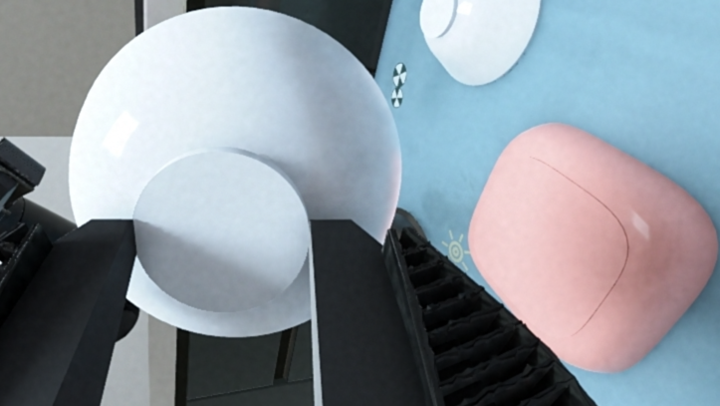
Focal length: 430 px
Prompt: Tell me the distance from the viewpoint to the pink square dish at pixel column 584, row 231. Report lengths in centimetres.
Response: 26.4 centimeters

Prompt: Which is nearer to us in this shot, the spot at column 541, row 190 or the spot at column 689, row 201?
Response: The spot at column 689, row 201

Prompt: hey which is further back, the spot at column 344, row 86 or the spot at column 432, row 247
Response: The spot at column 344, row 86

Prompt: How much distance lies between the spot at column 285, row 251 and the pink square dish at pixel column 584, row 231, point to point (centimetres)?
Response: 21.6 centimeters

